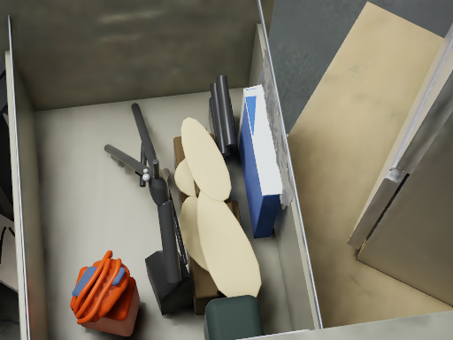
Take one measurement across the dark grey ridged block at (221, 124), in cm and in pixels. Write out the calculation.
True size ≈ 9.9 cm
Opposite edges: (215, 83), (227, 155)
Apparent size = √((227 − 215)² + (155 − 83)²) = 73 px
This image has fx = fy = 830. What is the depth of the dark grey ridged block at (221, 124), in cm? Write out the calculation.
Distance from the camera = focal length × true size / apparent size = 830 × 9.9 / 73 = 112.6 cm
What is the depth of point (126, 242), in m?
1.132
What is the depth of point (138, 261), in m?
1.122
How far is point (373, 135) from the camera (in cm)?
136.2
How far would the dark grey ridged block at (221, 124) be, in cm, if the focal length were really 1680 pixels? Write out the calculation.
Distance from the camera = focal length × true size / apparent size = 1680 × 9.9 / 73 = 227.8 cm
